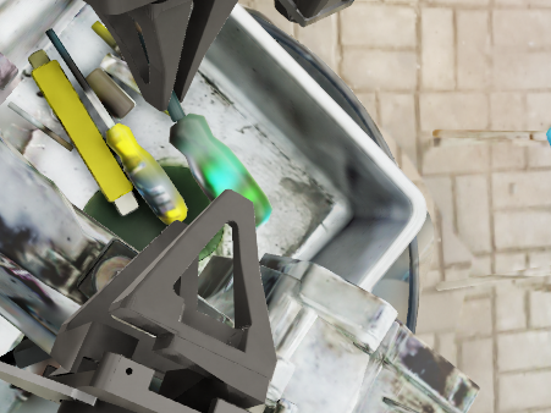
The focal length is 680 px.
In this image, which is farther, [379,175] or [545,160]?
[545,160]

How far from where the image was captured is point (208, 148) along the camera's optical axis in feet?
1.065

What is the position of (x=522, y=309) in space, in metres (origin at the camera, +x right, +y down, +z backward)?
(0.627, 0.262, -1.749)

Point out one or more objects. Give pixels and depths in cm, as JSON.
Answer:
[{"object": "yellow handled screwdriver", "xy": [121, 137], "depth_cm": 59.8}, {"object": "green handled screwdriver", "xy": [204, 166], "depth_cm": 32.4}, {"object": "box cutter", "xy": [61, 92], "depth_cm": 59.9}, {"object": "short dark cylinder", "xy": [117, 110], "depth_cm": 60.5}]

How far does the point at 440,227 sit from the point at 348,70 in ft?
1.455

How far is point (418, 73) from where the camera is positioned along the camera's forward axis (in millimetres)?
1651

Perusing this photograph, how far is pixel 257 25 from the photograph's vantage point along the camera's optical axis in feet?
1.778

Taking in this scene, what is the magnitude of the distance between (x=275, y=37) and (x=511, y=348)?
1338 millimetres

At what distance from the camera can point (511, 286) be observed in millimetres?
1739

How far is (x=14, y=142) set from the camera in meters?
0.600

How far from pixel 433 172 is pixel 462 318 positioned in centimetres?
36.8

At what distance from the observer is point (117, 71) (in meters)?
0.607

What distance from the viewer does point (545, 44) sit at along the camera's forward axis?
1754 millimetres

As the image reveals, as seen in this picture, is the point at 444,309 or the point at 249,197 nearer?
the point at 249,197

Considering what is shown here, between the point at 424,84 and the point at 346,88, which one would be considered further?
the point at 424,84

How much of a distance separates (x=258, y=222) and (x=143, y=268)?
62 mm

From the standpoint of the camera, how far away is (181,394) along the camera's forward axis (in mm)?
289

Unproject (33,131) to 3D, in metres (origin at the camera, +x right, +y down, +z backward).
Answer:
(-0.215, -0.067, -0.604)
